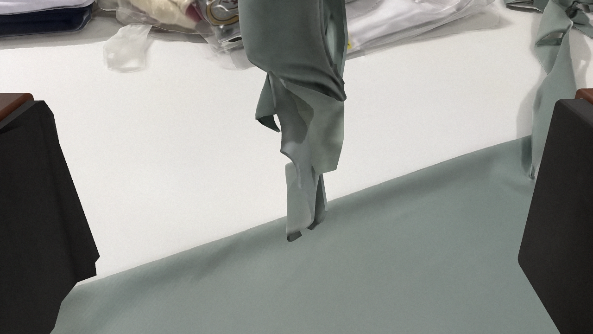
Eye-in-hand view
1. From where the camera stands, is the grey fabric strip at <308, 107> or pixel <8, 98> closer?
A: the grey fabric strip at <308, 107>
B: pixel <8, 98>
B
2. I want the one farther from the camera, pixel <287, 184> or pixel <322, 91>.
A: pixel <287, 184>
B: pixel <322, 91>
A
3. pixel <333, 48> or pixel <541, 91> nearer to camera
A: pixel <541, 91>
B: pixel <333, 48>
B
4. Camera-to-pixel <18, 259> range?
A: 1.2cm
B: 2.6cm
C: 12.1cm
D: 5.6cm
D
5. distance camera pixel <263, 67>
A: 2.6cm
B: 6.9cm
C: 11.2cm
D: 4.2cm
C
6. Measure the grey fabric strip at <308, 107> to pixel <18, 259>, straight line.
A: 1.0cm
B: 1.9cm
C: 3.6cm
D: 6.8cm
D
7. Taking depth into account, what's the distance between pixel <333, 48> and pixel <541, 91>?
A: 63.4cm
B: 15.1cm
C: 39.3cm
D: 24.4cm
C
